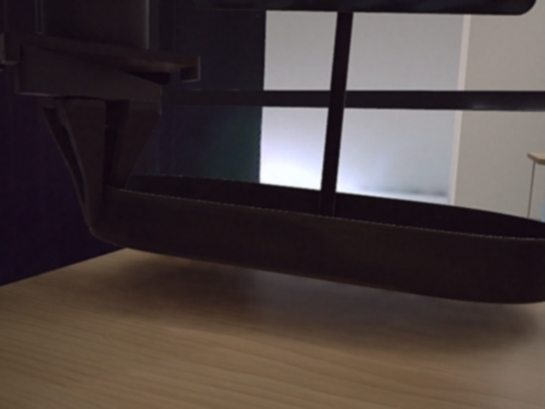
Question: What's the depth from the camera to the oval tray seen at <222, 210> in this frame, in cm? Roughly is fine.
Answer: 26

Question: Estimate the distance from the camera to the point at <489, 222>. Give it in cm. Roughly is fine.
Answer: 36

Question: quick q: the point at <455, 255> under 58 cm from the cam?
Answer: yes

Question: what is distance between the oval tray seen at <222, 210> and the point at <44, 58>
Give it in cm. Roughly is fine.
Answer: 11

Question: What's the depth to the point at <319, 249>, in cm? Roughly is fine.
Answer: 25

